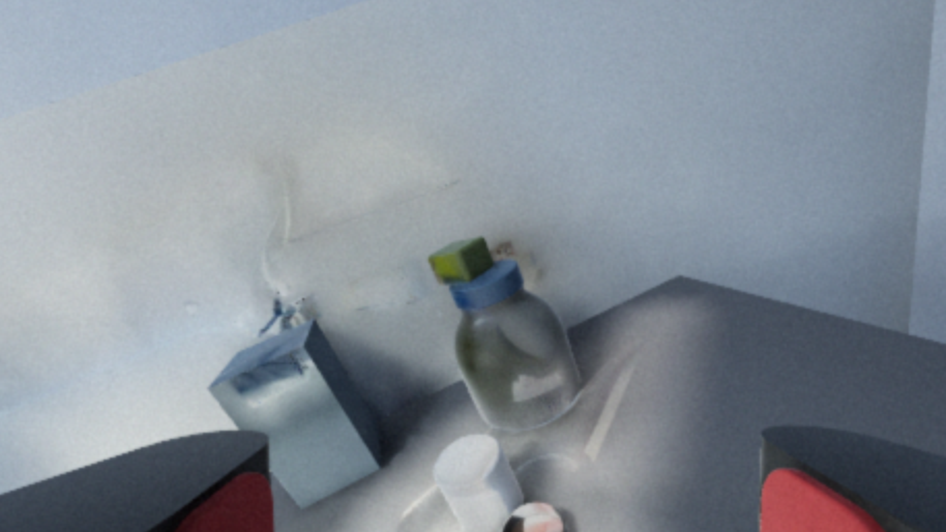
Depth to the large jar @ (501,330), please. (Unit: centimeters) Around 45 cm
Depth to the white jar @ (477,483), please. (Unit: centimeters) Around 34 cm
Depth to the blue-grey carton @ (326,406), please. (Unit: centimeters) Around 48 cm
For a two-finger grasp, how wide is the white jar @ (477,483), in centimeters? Around 7 cm
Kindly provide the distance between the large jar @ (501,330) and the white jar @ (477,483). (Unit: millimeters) Around 172 mm
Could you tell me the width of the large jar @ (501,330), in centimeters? Around 14 cm
